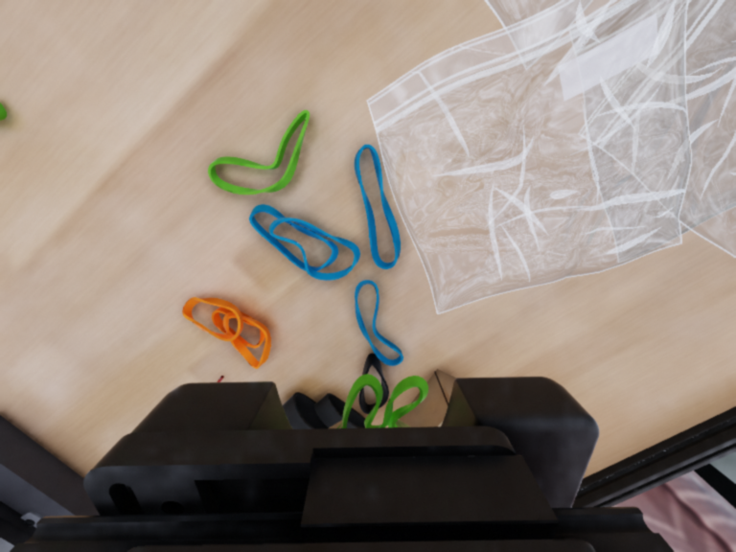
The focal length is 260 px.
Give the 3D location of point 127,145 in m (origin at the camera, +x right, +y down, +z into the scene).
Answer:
(-0.149, -0.081, 0.163)

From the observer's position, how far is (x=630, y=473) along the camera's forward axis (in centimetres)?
26.0

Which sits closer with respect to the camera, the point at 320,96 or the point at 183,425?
the point at 183,425

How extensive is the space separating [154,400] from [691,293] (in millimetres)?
450

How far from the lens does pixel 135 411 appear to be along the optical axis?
0.230m

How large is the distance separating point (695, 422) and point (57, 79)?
0.565 m

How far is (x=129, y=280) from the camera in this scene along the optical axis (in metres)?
0.191

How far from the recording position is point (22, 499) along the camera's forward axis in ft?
0.749

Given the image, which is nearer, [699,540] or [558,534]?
[558,534]

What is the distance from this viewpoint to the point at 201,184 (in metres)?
0.171

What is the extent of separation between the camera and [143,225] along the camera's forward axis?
0.586ft

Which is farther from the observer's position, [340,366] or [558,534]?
[340,366]

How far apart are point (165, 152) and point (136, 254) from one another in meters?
0.075

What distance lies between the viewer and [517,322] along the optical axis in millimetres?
212

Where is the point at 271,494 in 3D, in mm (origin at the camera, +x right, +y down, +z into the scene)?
(-15, 33, 40)

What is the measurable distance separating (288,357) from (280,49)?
0.208 meters

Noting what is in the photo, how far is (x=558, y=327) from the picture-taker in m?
0.214
